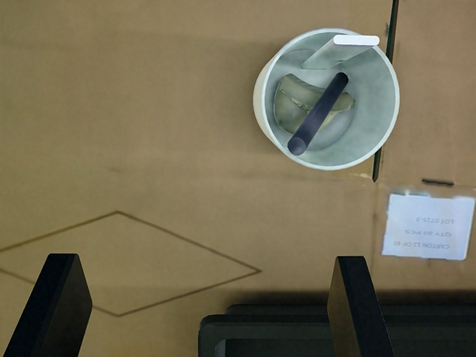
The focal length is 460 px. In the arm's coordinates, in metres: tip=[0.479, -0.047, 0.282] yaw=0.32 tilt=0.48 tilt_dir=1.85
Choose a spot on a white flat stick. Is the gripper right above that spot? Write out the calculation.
White flat stick: at (328, 53)
Spot straight below the gripper: (220, 158)
Error right in the image ≈ 0.058 m
Error up in the image ≈ 0.068 m
Image right, in the arm's axes = (cos(yaw), sin(yaw)) = (cos(0.32), sin(0.32)) = (0.949, 0.315)
Image up, in the arm's axes = (-sin(yaw), cos(yaw)) = (-0.315, 0.949)
Move = error right × image right + error up × image up = 0.058 × (0.949, 0.315) + 0.068 × (-0.315, 0.949) = (0.034, 0.083) m
New position = tip + move = (0.479, -0.047) + (0.034, 0.083) = (0.513, 0.036) m
Length of the move = √(0.034² + 0.083²) = 0.090 m
Lined up (within 0.02 m)? 0.090 ≥ 0.02, so no
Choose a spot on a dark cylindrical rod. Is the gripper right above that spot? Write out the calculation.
Dark cylindrical rod: at (306, 135)
Spot straight below the gripper: (220, 158)
Error right in the image ≈ 0.052 m
Error up in the image ≈ 0.024 m
Image right, in the arm's axes = (cos(yaw), sin(yaw)) = (cos(0.32), sin(0.32)) = (0.949, 0.315)
Image up, in the arm's axes = (-sin(yaw), cos(yaw)) = (-0.315, 0.949)
Move = error right × image right + error up × image up = 0.052 × (0.949, 0.315) + 0.024 × (-0.315, 0.949) = (0.042, 0.039) m
New position = tip + move = (0.479, -0.047) + (0.042, 0.039) = (0.521, -0.008) m
Length of the move = √(0.042² + 0.039²) = 0.057 m
Lined up (within 0.02 m)? 0.057 ≥ 0.02, so no
